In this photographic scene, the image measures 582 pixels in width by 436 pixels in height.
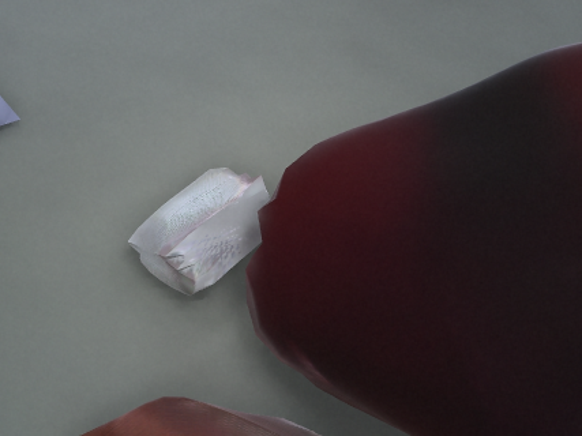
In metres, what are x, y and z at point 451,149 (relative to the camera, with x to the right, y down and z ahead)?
(0.047, -0.020, 0.160)

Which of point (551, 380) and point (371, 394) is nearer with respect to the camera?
point (551, 380)

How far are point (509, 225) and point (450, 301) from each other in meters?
0.022

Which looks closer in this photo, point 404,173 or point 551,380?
point 551,380

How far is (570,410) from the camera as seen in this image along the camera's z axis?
0.375 feet

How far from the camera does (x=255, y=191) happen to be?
20.2 centimetres

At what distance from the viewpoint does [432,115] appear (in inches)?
7.13

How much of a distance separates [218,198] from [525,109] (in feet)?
0.351

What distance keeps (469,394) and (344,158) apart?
8.2 centimetres

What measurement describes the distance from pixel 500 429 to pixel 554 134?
0.078 m

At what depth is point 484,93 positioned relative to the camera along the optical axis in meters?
0.179

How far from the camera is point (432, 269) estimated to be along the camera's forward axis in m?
0.134

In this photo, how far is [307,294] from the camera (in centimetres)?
15.7

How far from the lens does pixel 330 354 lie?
0.152m

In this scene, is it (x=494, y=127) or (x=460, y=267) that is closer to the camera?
(x=460, y=267)

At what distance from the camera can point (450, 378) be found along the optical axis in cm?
13.0

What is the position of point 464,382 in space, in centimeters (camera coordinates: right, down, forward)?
(4.1, 3.9, 12.8)
